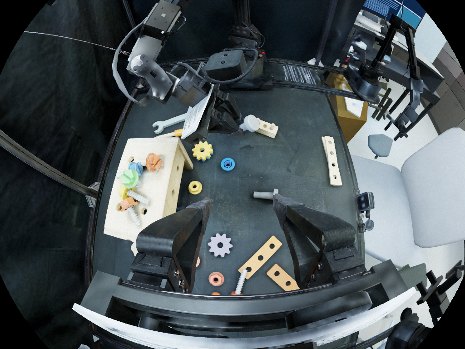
In the left-right direction, the spot at pixel [221, 83] is displaced from the claw by 23 millimeters left.
For the fingertips to be even with the toy strip @ [263, 250], the arm must advance 108 millimeters.
The end effector reaches the purple gear @ [226, 247] with its fingertips after moving 24 millimeters left, 216 millimeters down and 112 millimeters forward.
